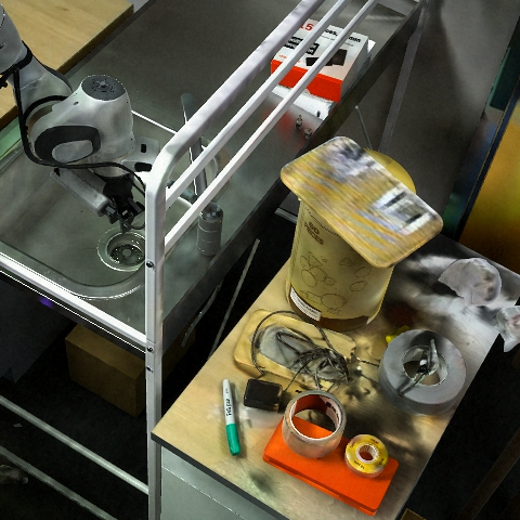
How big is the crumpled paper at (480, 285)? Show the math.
Physical span ≈ 10.3 cm
Opposite edges: (452, 262), (496, 298)
Span in the image = √((496 − 452)² + (298 − 262)²) = 57 px
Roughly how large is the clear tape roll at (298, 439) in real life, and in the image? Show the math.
Physical span ≈ 10.6 cm
Opposite edges: (302, 455), (324, 391)
Span in the image = √((324 − 302)² + (455 − 391)²) = 68 px
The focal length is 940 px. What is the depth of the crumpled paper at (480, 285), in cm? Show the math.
Depth = focal length × physical span / span in the image = 940 × 10.3 / 57 = 169.9 cm
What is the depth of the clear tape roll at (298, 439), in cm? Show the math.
Depth = focal length × physical span / span in the image = 940 × 10.6 / 68 = 146.5 cm
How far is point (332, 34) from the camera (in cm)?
199.0
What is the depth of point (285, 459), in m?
1.460
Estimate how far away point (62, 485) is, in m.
2.347
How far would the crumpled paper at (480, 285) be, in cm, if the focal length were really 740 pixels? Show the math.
Depth = focal length × physical span / span in the image = 740 × 10.3 / 57 = 133.7 cm
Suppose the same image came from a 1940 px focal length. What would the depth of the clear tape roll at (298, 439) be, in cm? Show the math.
Depth = focal length × physical span / span in the image = 1940 × 10.6 / 68 = 302.4 cm
